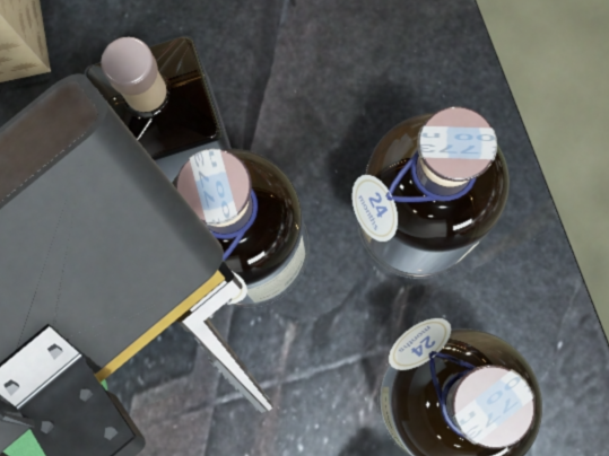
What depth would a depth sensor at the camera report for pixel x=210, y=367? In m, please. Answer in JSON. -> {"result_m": 0.743}
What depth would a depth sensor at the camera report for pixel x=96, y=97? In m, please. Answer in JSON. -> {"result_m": 0.291}
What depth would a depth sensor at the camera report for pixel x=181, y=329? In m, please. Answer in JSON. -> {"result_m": 0.748}
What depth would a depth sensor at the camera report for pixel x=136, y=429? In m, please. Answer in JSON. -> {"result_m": 0.311}
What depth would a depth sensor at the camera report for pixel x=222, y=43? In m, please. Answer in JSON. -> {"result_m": 0.787}
